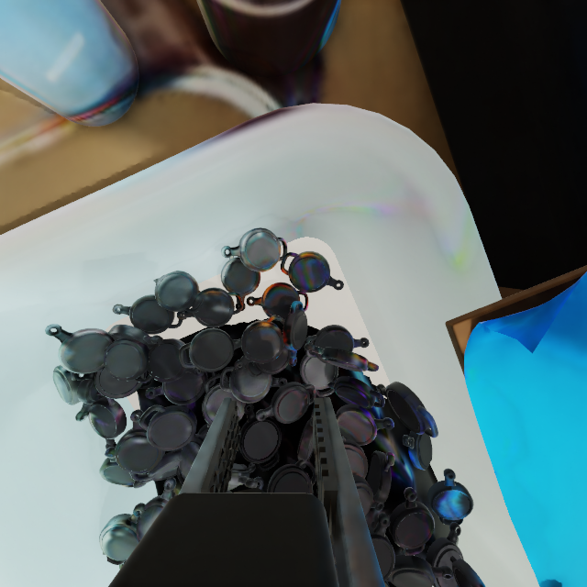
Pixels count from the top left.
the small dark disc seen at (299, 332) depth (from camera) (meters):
0.153
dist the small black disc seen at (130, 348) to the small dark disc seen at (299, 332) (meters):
0.100
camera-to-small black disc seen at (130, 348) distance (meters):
0.144
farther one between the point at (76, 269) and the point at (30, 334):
point at (30, 334)
